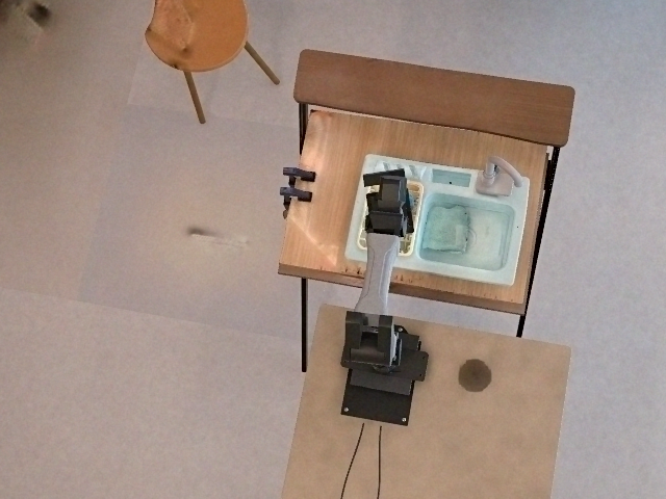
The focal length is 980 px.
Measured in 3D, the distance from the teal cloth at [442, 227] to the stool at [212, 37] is 1.01 m.
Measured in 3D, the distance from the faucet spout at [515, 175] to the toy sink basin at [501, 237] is 0.24 m.
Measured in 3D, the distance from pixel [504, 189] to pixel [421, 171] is 0.19 m.
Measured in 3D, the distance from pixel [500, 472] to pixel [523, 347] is 0.29 m.
